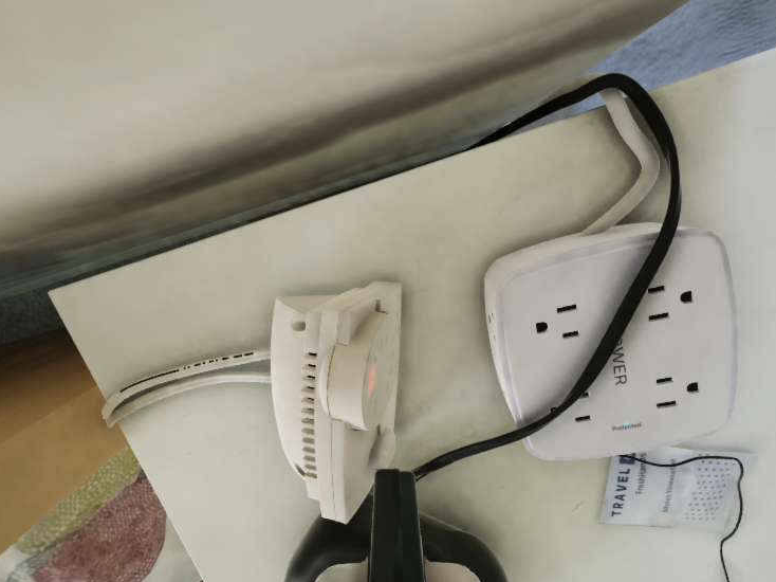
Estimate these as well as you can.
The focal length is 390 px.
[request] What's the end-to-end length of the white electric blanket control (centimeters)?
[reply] 10.6
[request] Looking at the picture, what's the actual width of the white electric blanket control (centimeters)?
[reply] 6.8
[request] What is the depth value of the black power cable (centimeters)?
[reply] 16.0
